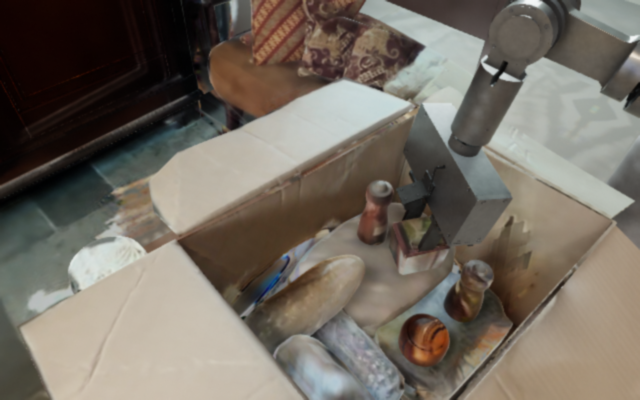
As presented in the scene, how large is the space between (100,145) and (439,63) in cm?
108.4

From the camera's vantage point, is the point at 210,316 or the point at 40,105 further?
the point at 40,105

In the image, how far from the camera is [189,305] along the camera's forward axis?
1.479ft

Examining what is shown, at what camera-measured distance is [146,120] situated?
5.137 ft

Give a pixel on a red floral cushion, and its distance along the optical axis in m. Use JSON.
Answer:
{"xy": [349, 37], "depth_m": 1.241}

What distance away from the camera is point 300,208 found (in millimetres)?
645

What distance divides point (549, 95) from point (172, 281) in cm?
203.5

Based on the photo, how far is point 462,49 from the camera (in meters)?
2.290

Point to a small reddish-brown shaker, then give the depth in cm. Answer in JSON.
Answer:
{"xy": [373, 229], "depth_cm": 70.7}

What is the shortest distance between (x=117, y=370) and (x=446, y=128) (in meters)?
0.430

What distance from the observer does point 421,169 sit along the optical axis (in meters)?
0.585

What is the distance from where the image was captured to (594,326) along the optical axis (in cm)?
50.2

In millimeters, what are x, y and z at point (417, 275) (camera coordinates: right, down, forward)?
(151, 117, 705)

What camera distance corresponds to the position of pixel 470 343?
65.5cm

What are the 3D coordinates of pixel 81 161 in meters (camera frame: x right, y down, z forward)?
(-0.846, -0.137, 1.617)

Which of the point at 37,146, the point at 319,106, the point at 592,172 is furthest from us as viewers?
the point at 592,172

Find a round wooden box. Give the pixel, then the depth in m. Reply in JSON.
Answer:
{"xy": [427, 338], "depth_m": 0.617}

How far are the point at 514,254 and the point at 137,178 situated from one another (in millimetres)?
1276

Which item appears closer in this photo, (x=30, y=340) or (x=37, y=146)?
(x=30, y=340)

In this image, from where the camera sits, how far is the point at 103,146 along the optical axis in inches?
58.55
